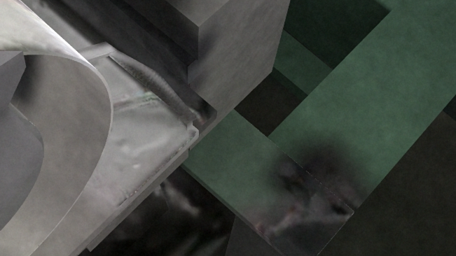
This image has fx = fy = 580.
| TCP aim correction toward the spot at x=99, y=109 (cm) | left 9.2, down 7.5 |
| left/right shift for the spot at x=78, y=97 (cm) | left 10.5 |
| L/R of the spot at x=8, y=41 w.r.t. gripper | left |
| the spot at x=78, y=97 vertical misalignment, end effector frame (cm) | down 7.1 |
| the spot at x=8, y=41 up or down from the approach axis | down |
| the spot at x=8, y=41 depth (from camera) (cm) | 22.0 |
